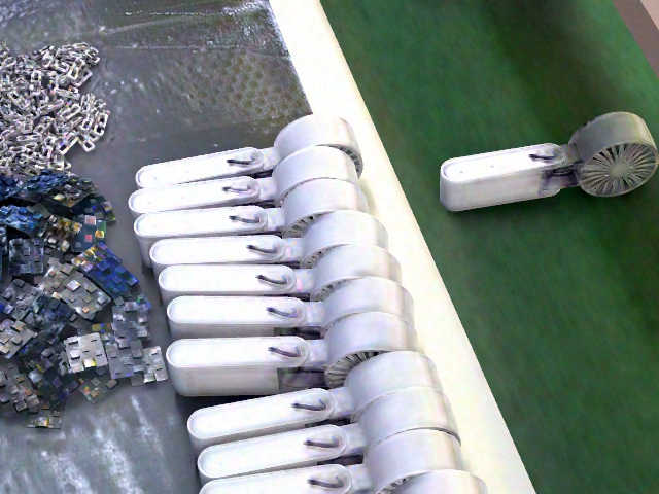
Question: Depth of the surface at (391, 128) minus depth of the surface at (263, 256)?
[a] 157 millimetres
[b] 76 millimetres
Answer: a

Question: ok so the surface at (257, 278) and the surface at (316, 7), which one is further away from the camera in this shot
[a] the surface at (257, 278)
[b] the surface at (316, 7)
Answer: b

Question: How far does the camera sit from the surface at (64, 122)?
[a] 1159 millimetres
[b] 477 millimetres
[c] 1806 millimetres
[d] 744 millimetres
Answer: a

Question: Work out how far the surface at (632, 291) is from the camera's viewpoint.
[a] 1578 millimetres
[b] 1085 millimetres
Answer: b

Question: What's the distance from my viewpoint to the surface at (136, 284)?
[a] 347 millimetres
[b] 603 millimetres
[c] 1047 millimetres
Answer: c

